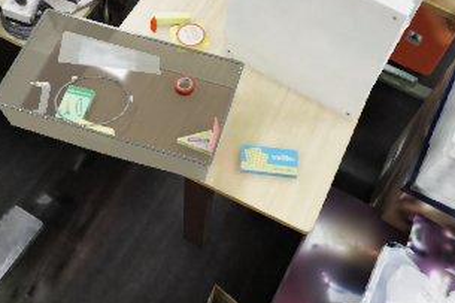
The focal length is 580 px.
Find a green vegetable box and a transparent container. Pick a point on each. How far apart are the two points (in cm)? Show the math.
Green vegetable box: pixel (78, 96), depth ≈ 142.8 cm
Transparent container: pixel (157, 99), depth ≈ 146.3 cm
Difference across the image ≈ 19.0 cm
Depth difference = 146.3 - 142.8 = 3.5 cm
Distance = sqrt(difference across the image^2 + depth difference^2) = sqrt(19.0^2 + 3.5^2) = 19.3 cm
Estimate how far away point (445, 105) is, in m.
1.673
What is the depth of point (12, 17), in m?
1.566
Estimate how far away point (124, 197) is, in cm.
223.0
